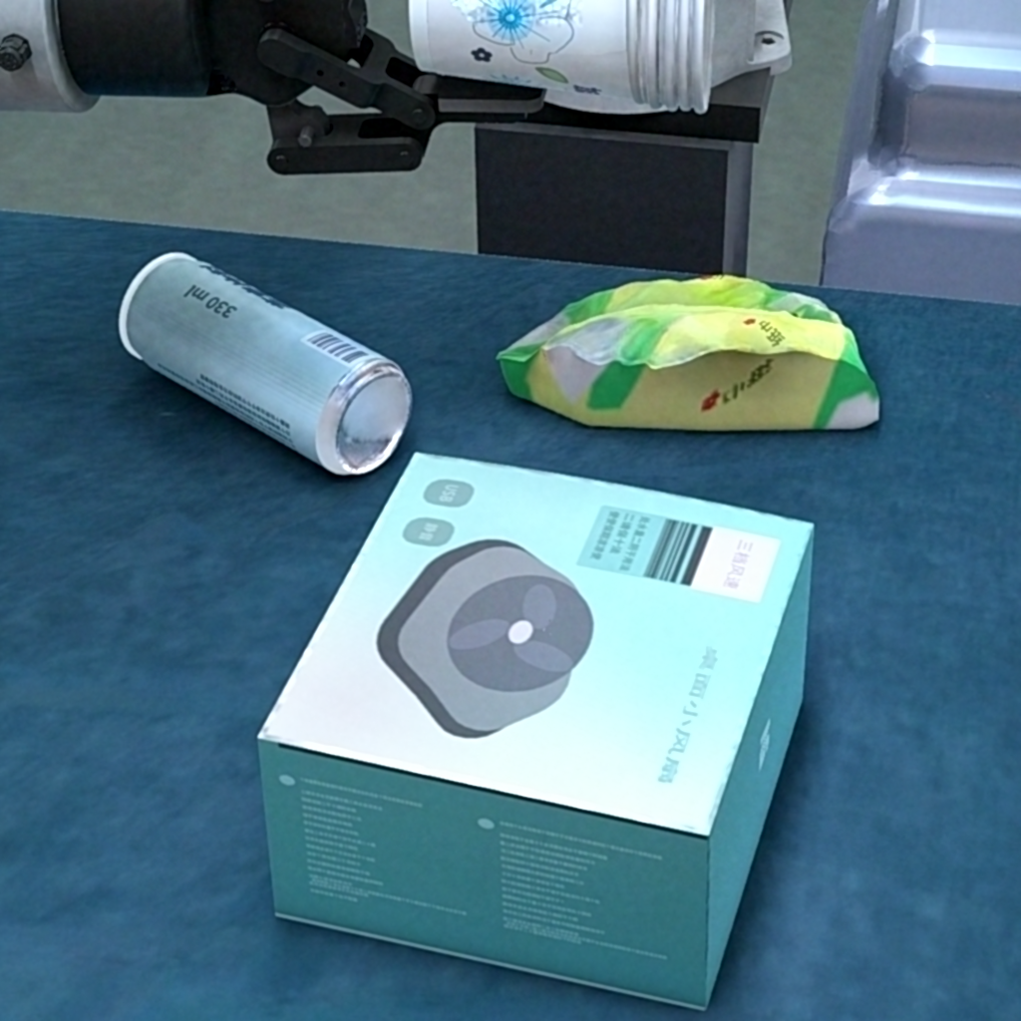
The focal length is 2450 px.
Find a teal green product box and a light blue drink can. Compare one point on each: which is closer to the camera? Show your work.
Teal green product box: at (581, 696), depth ≈ 84.8 cm
Light blue drink can: at (207, 329), depth ≈ 110.3 cm
Comparison: 84.8 < 110.3
Closer: teal green product box
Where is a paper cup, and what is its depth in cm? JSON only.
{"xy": [454, 41], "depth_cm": 85.7}
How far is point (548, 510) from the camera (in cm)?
92.6
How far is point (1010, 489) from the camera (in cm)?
108.3
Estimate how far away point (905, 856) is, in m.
0.912
